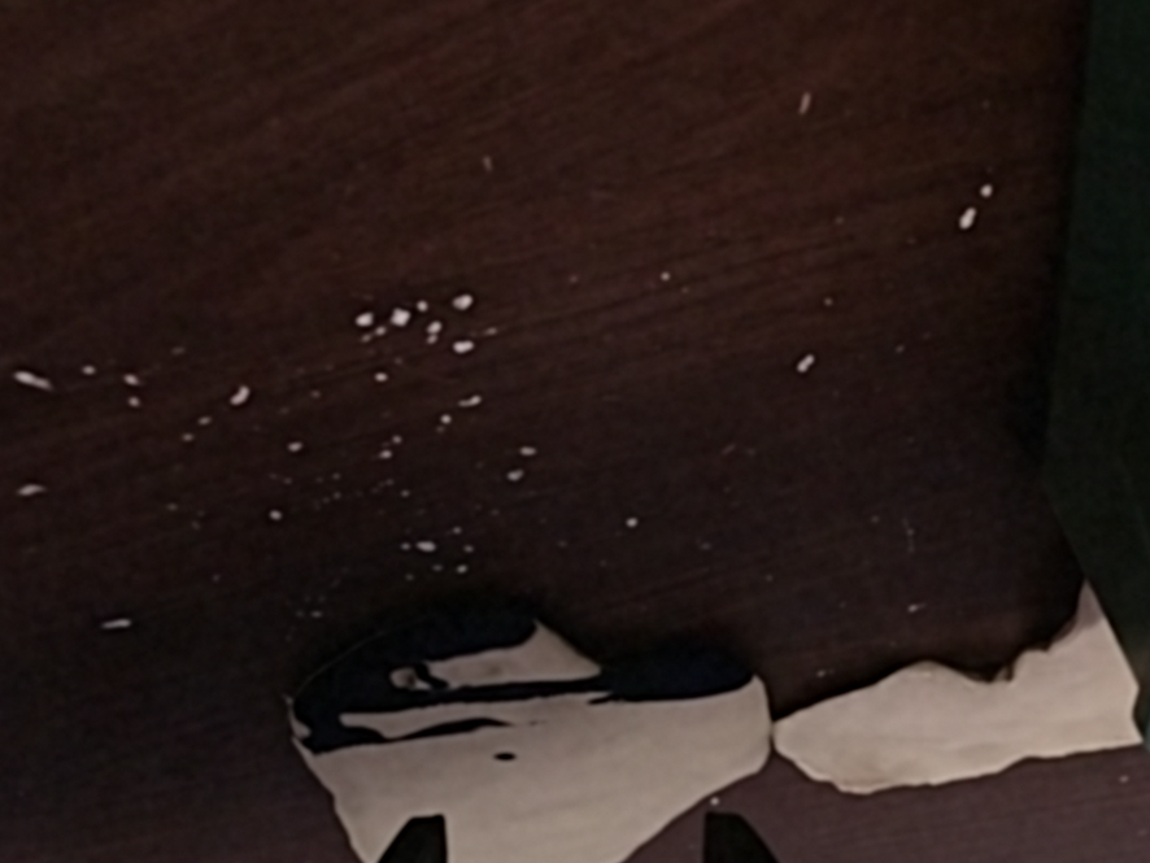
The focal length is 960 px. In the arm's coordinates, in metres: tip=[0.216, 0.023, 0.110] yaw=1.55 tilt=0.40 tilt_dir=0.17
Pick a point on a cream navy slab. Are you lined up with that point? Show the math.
Cream navy slab: at (482, 754)
Spot straight below the gripper: (524, 303)
Error right in the picture ≈ -0.022 m
Error up in the picture ≈ -0.197 m
Picture right, in the arm's axes = (cos(yaw), sin(yaw)) = (cos(1.55), sin(1.55)) = (0.021, 1.000)
Picture up, in the arm's axes = (-sin(yaw), cos(yaw)) = (-1.000, 0.021)
Move = error right × picture right + error up × picture up = -0.022 × (0.021, 1.000) + (-0.197) × (-1.000, 0.021) = (0.197, -0.026) m
Target = tip + move = (0.216, 0.023) + (0.197, -0.026) = (0.413, -0.003) m
Distance to move = √(0.197² + (-0.026)²) = 0.199 m
Lined up (within 0.02 m)? 0.199 ≥ 0.02, so no
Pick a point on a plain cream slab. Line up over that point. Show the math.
Plain cream slab: at (980, 731)
Spot straight below the gripper: (524, 303)
Error right in the picture ≈ 0.182 m
Error up in the picture ≈ -0.228 m
Picture right, in the arm's axes = (cos(yaw), sin(yaw)) = (cos(1.55), sin(1.55)) = (0.021, 1.000)
Picture up, in the arm's axes = (-sin(yaw), cos(yaw)) = (-1.000, 0.021)
Move = error right × picture right + error up × picture up = 0.182 × (0.021, 1.000) + (-0.228) × (-1.000, 0.021) = (0.232, 0.177) m
Target = tip + move = (0.216, 0.023) + (0.232, 0.177) = (0.448, 0.200) m
Distance to move = √(0.232² + 0.177²) = 0.292 m
Lined up before the move (within 0.02 m)? 0.292 ≥ 0.02, so no
